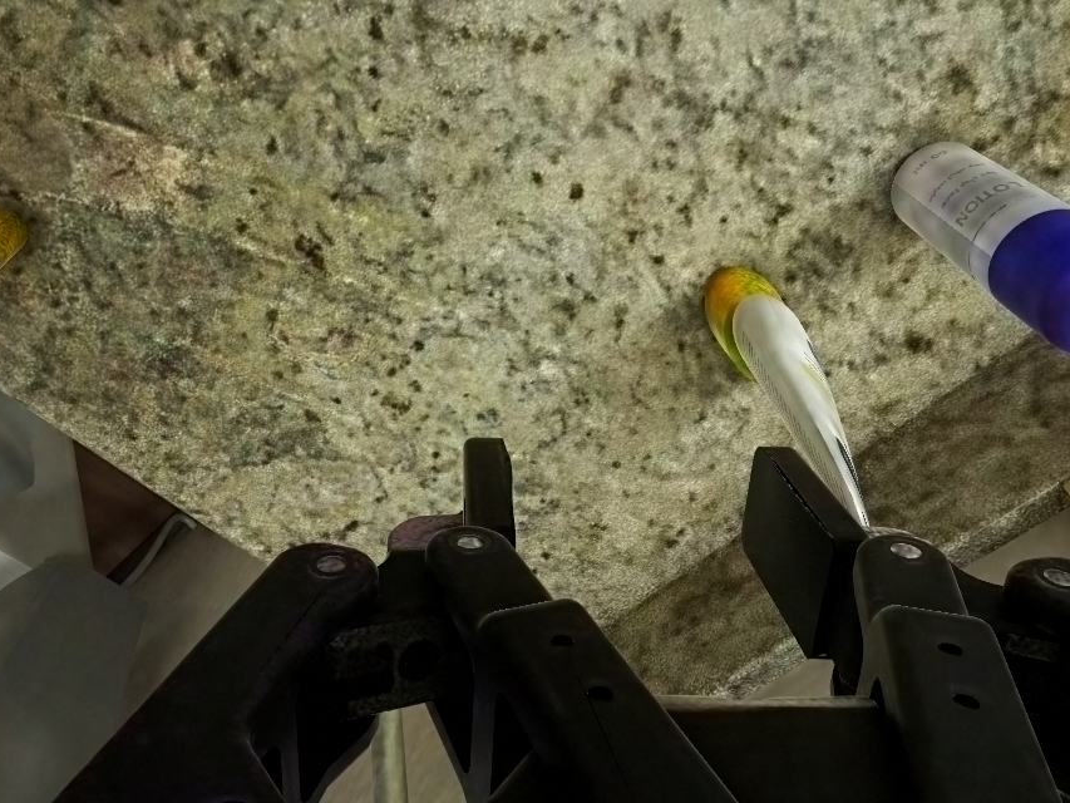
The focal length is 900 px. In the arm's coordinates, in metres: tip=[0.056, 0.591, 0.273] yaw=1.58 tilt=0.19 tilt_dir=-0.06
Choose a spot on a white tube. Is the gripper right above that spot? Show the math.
White tube: pixel (763, 324)
Where the gripper would land: (547, 146)
Error right in the image ≈ 0.083 m
Error up in the image ≈ -0.049 m
Image right, in the arm's axes = (cos(yaw), sin(yaw)) = (cos(1.58), sin(1.58)) = (-0.009, 1.000)
Image up, in the arm's axes = (-sin(yaw), cos(yaw)) = (-1.000, -0.009)
Move = error right × image right + error up × image up = 0.083 × (-0.009, 1.000) + (-0.049) × (-1.000, -0.009) = (0.048, 0.083) m
Goal = tip + move = (0.056, 0.591) + (0.048, 0.083) = (0.104, 0.674) m
Length of the move = √(0.048² + 0.083²) = 0.096 m
Lined up (within 0.02 m)? 0.096 ≥ 0.02, so no
